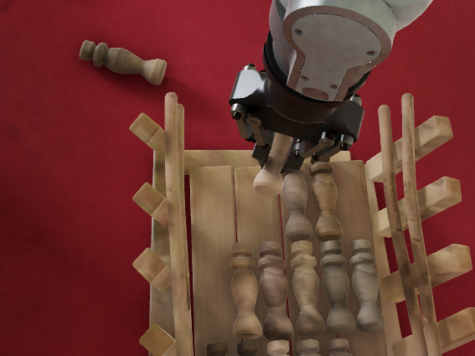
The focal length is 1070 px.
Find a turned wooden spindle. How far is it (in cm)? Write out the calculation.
Position in the image: (107, 56)
Edges: (80, 49), (164, 73)
Apparent span = √((164 - 80)² + (73 - 49)²) = 87 px
Real span ≈ 7.7 cm
Depth = focal length · real span / apparent span = 1070 · 7.7 / 87 = 94.7 cm
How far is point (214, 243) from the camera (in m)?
0.86
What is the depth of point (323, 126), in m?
0.73
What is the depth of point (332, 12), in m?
0.53
